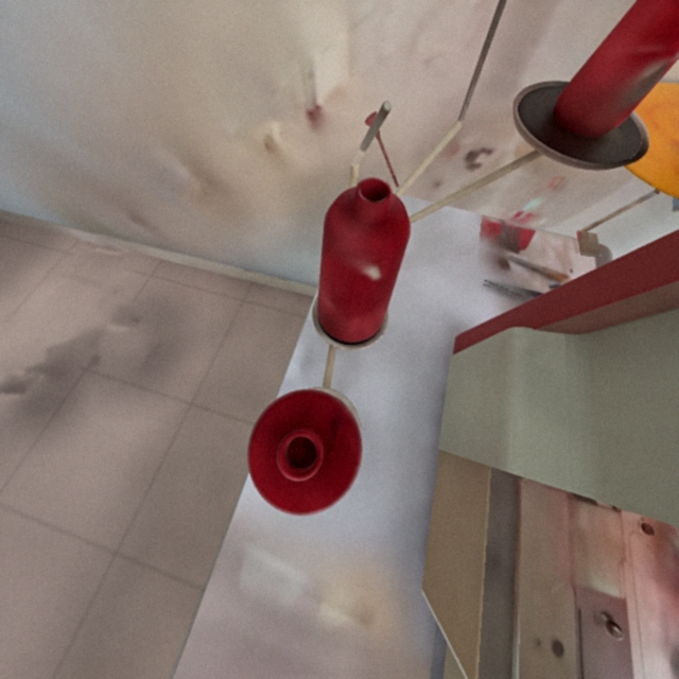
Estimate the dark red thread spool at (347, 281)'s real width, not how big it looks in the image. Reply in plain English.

Probably around 5.3 centimeters.

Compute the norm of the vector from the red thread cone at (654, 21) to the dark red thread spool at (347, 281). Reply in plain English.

roughly 31.9 centimeters

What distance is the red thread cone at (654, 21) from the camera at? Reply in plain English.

Estimated at 17.3 centimeters.

